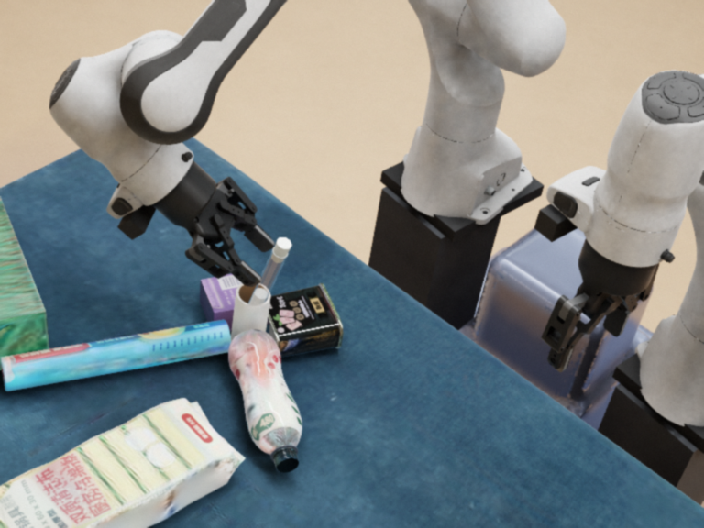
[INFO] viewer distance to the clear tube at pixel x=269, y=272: 1.6 metres.
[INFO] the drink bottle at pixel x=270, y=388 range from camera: 1.6 metres.
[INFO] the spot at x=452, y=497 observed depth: 1.6 metres.
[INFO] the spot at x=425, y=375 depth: 1.7 metres.
